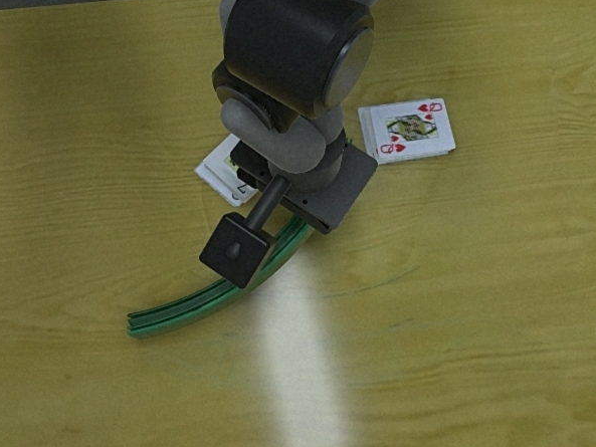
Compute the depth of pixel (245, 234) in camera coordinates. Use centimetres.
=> Pixel (245, 234) lies at roughly 40.1cm from the camera.
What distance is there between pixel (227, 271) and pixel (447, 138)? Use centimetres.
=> Pixel (227, 271) and pixel (447, 138) sit about 32.3cm from each other.
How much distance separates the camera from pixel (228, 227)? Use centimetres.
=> Pixel (228, 227) is at a depth of 40.3cm.
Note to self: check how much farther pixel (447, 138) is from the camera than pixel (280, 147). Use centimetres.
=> Relative to pixel (280, 147), pixel (447, 138) is further back by 25.6cm.
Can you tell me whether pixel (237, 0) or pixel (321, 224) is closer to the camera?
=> Comparing pixel (237, 0) with pixel (321, 224), the nearer to the camera is pixel (237, 0).
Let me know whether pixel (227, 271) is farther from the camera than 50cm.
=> No.
